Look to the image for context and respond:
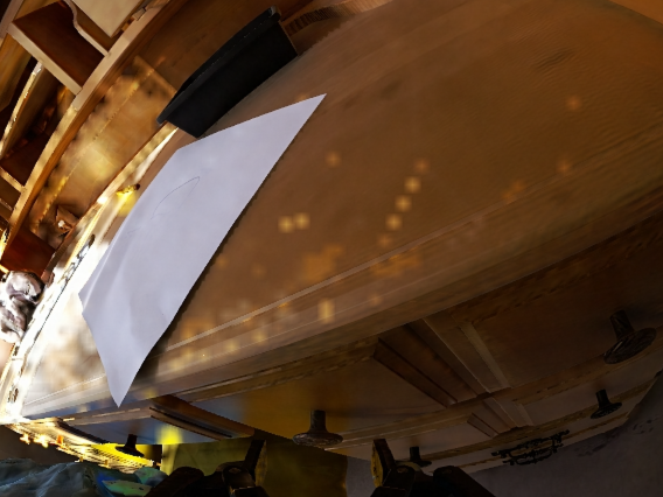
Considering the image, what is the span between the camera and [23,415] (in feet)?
0.978

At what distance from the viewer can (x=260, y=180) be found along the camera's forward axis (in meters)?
0.194

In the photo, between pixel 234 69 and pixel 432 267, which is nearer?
pixel 432 267

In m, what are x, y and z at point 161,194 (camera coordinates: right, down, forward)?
(-0.166, -0.054, 0.327)

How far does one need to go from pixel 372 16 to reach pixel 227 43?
0.245 m

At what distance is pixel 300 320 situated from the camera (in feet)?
0.383

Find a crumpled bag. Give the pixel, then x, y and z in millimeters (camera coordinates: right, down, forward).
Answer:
(14, 288), at (-702, 86, 584)

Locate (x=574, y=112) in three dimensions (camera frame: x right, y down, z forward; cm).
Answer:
(7.9, -4.4, 9.3)

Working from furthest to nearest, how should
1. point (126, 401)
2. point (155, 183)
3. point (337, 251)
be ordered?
point (155, 183), point (126, 401), point (337, 251)

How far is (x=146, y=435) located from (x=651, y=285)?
1.302 ft

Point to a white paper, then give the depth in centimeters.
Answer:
(137, 273), 23.5 centimeters

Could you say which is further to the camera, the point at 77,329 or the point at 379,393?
the point at 77,329

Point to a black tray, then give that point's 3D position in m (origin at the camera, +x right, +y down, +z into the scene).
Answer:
(243,51), at (-0.084, -0.192, 0.311)

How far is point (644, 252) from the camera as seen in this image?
0.106m

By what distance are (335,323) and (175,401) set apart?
0.186 metres

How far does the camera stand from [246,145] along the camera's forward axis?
0.807 feet

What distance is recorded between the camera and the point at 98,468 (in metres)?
0.284

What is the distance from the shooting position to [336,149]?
0.165 meters

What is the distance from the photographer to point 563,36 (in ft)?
0.379

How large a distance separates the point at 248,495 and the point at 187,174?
0.889 ft
